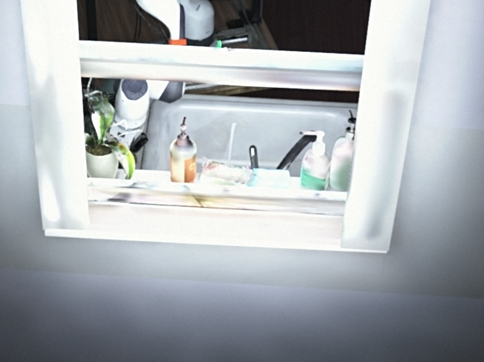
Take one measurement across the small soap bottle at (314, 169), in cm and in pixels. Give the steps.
Physical size ≈ 6.7 cm
Edge pixels: (301, 168), (329, 171)
Apparent size = √((329 − 301)² + (171 − 168)²) = 28 px
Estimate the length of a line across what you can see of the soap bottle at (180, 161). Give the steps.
Physical size ≈ 6.1 cm
Edge pixels: (170, 161), (196, 161)
Apparent size = 196 − 170 = 26 px
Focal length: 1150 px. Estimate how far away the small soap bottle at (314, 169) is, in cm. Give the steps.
Depth = focal length × physical size / apparent size = 1150 × 6.7 / 28 = 275.2 cm
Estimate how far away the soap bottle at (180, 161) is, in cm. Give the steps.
Depth = focal length × physical size / apparent size = 1150 × 6.1 / 26 = 269.8 cm
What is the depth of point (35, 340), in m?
2.967
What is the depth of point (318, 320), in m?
2.825
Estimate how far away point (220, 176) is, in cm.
274.4
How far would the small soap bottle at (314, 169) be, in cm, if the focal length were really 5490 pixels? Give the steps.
Depth = focal length × physical size / apparent size = 5490 × 6.7 / 28 = 1313.7 cm
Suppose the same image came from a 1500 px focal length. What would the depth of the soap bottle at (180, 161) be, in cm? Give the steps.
Depth = focal length × physical size / apparent size = 1500 × 6.1 / 26 = 351.9 cm
